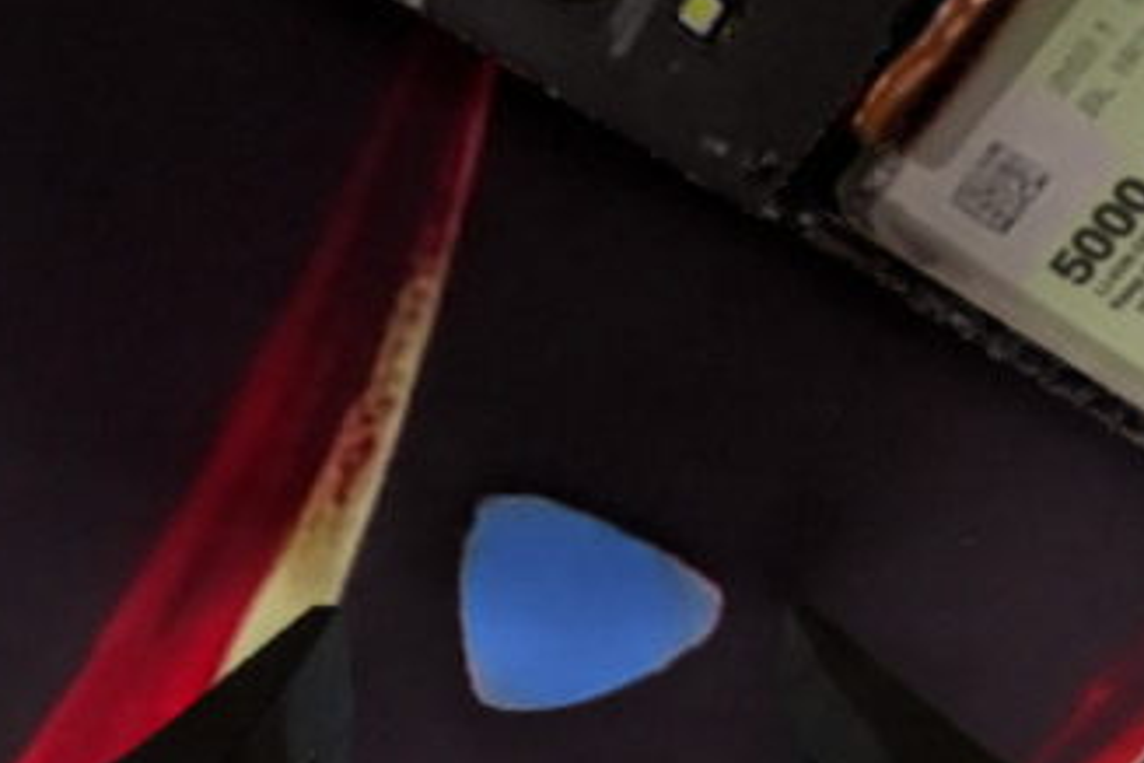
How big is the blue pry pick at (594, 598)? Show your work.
Actual size: about 2.9 cm
Endpoints: (459, 598), (724, 598)
Size in the image = 724 - 459 = 265 px
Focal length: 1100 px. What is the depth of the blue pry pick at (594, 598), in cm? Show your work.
Depth = focal length * actual size / size in the image = 1100 * 2.9 / 265 = 12.0 cm
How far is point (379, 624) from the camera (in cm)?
12.5
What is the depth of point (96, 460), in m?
0.114
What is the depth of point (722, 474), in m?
0.114
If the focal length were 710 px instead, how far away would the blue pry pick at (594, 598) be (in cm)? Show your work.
Depth = focal length * actual size / size in the image = 710 * 2.9 / 265 = 7.8 cm
